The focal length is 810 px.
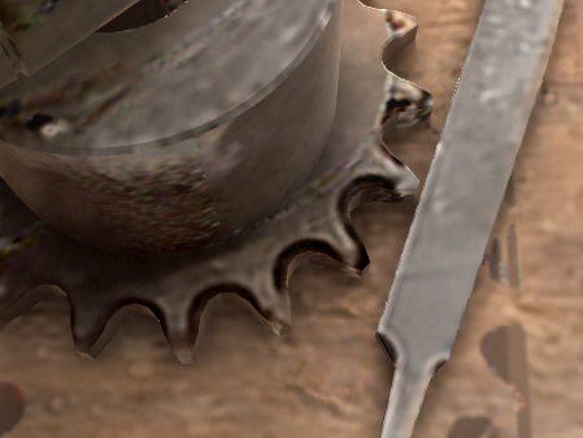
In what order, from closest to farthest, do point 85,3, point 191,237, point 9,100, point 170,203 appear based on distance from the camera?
1. point 85,3
2. point 9,100
3. point 170,203
4. point 191,237

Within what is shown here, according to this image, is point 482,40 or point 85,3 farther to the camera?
point 482,40

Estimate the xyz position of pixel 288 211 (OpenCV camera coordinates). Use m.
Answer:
(-0.001, -0.002, 0.215)

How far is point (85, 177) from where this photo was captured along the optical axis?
0.544ft

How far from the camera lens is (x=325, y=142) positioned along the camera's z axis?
220 millimetres

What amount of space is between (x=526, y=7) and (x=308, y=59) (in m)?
0.107

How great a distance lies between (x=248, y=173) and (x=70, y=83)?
0.148 feet

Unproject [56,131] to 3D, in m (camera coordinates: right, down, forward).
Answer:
(-0.046, -0.017, 0.156)

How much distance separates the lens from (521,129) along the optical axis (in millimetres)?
229

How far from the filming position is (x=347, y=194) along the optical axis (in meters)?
0.217

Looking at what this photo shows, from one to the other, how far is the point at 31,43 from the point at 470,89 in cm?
13.8

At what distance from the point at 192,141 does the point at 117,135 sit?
0.57 inches

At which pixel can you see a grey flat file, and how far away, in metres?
[479, 147], 0.227 metres

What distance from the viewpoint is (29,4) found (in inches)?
5.03

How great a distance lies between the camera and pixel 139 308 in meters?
0.212

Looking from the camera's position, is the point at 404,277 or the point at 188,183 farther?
the point at 404,277

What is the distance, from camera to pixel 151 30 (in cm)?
16.4

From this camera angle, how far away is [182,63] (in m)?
0.161
